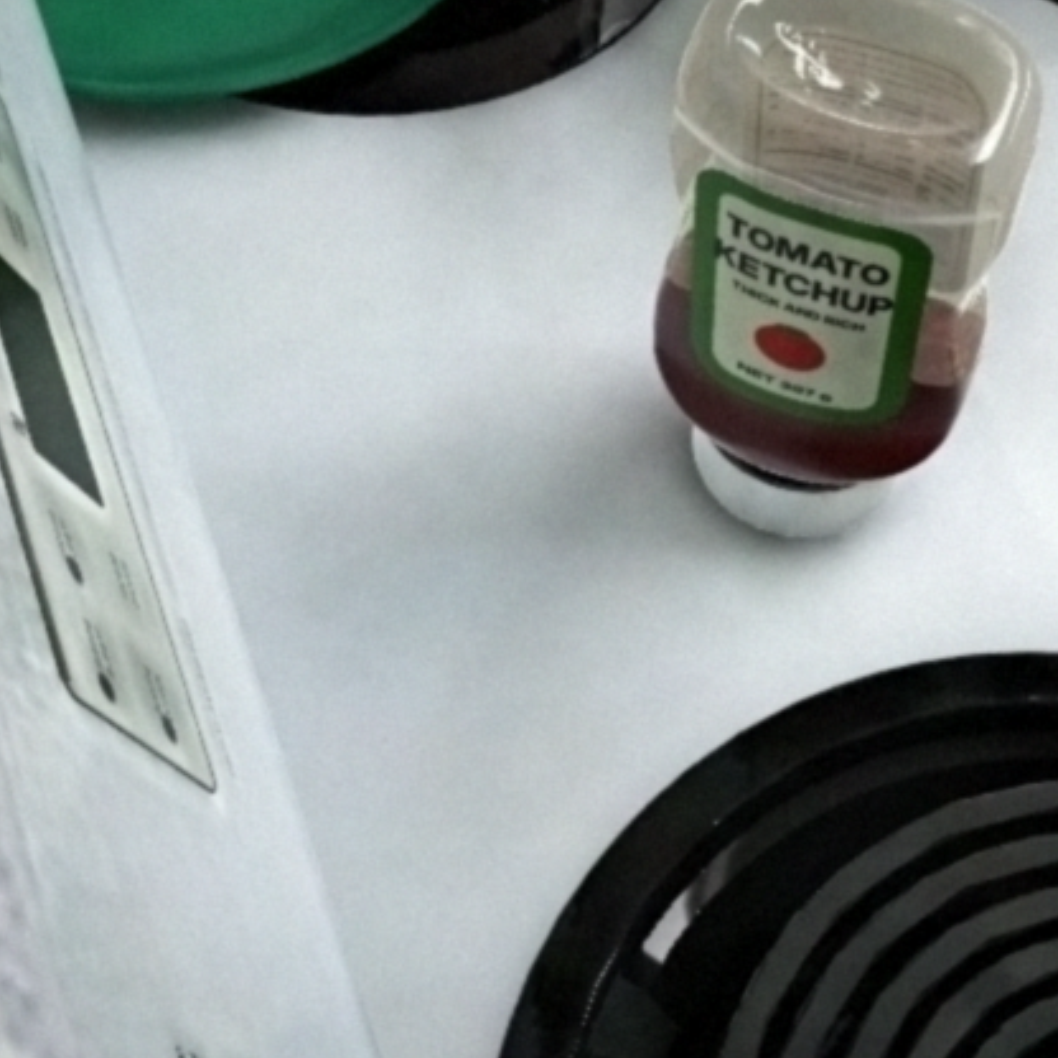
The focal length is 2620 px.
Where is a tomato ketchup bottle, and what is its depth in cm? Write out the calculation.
Position in the image: (881, 245)
Endpoints: (674, 184), (989, 270)
Span in pixels = √((989 − 674)² + (270 − 184)²) = 327 px
Physical span ≈ 6.8 cm
Depth = focal length × physical span ÷ span in pixels = 2620 × 6.8 ÷ 327 = 54.5 cm
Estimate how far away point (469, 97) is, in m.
0.69
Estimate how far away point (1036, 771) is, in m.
0.61
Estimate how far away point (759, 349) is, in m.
0.57
